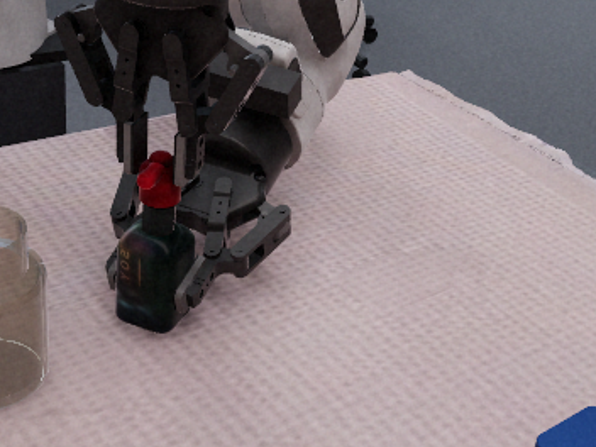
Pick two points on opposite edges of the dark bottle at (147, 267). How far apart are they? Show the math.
Real size: about 4.7 cm
Edges: (116, 266), (187, 270)
Apparent size = sqrt((187 - 116)^2 + (270 - 266)^2) = 71 px
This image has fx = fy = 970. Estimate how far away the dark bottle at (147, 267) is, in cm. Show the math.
Distance = focal length * real size / apparent size = 970 * 4.7 / 71 = 64.2 cm
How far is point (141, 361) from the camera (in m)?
0.651
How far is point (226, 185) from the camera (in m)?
0.716
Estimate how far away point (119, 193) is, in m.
0.715
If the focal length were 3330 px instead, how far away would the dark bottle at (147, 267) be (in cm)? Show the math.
Distance = focal length * real size / apparent size = 3330 * 4.7 / 71 = 220.4 cm
